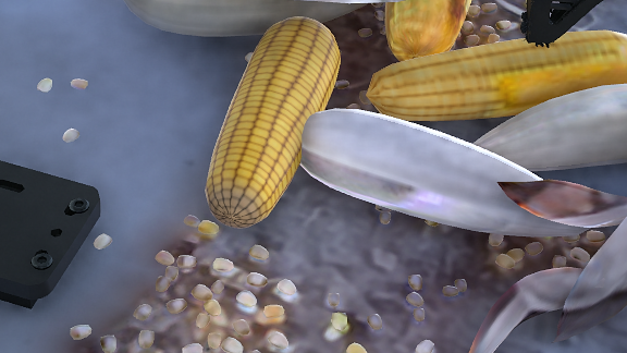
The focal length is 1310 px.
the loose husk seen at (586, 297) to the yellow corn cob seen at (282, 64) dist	20 centimeters
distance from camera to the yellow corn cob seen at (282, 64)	68 centimeters
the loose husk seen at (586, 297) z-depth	61 centimeters
